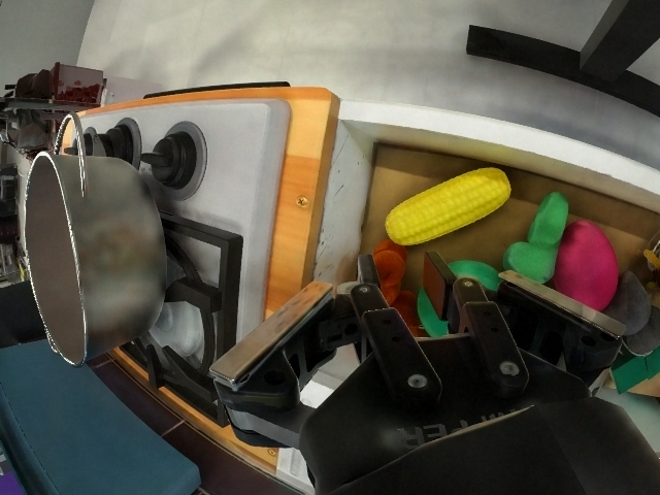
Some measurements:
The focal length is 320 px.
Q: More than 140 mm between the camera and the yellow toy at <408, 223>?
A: Yes.
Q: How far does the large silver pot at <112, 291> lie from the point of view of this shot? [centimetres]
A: 12.9 cm.
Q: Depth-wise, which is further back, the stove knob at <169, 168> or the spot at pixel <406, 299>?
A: The spot at pixel <406, 299>.
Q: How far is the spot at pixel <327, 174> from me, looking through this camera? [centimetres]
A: 16.9 cm.
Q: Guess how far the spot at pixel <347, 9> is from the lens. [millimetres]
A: 674 mm.
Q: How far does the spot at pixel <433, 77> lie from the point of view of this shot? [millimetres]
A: 627 mm.
